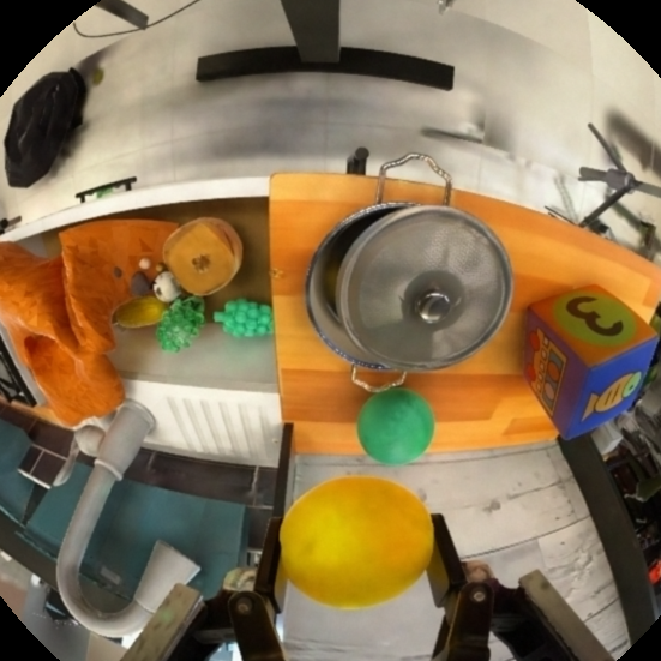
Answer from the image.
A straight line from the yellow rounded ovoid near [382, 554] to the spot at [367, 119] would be 0.757 meters long.
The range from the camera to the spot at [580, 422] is 0.139 meters.
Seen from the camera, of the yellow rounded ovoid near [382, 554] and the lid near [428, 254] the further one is the lid.
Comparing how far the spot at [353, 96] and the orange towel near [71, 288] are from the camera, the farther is the spot at [353, 96].
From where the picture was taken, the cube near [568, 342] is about 0.136 meters away.
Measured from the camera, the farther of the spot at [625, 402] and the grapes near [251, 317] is the grapes near [251, 317].
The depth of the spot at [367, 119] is 0.559 meters.
